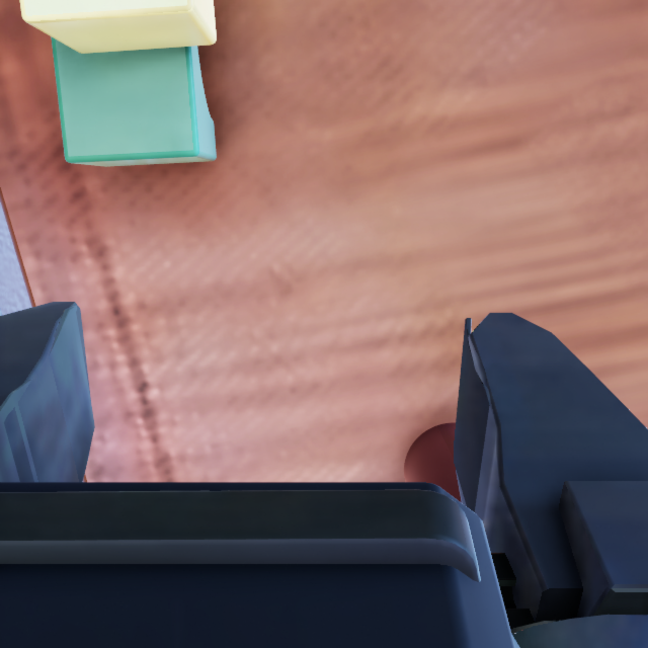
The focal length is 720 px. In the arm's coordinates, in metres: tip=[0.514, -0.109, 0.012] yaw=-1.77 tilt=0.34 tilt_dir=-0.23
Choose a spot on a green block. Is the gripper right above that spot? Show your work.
Green block: at (117, 101)
Where the gripper would land: (295, 290)
Offset right in the picture: about -0.037 m
Offset up in the picture: about 0.046 m
Picture right, in the arm's axes = (cos(yaw), sin(yaw)) = (cos(-1.77), sin(-1.77)) = (-0.198, -0.980)
Picture up, in the arm's axes = (-sin(yaw), cos(yaw)) = (0.980, -0.198)
Move = offset right * picture right + offset up * picture up = -0.037 * (-0.198, -0.980) + 0.046 * (0.980, -0.198) = (0.052, 0.027) m
Goal = tip + move = (0.514, -0.109) + (0.052, 0.027) = (0.566, -0.082) m
Distance to move = sqrt(0.052^2 + 0.027^2) = 0.059 m
Lined up (within 0.02 m)? 0.059 >= 0.02, so no
